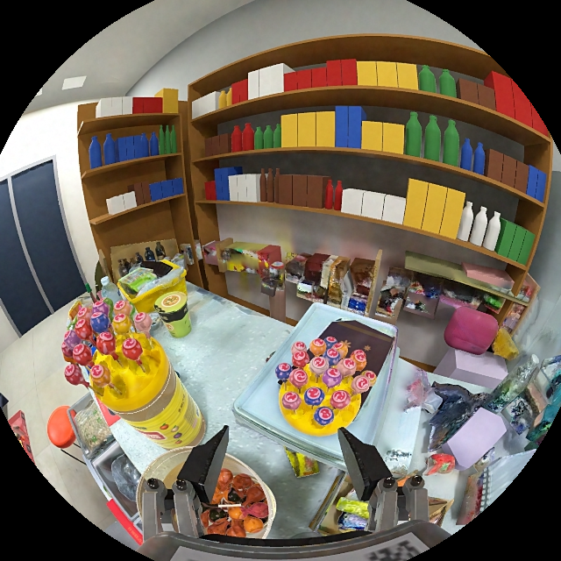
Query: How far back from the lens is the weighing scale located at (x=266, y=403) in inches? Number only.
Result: 12
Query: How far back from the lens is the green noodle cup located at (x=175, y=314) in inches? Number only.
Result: 21
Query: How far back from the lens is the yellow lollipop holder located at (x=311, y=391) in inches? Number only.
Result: 9
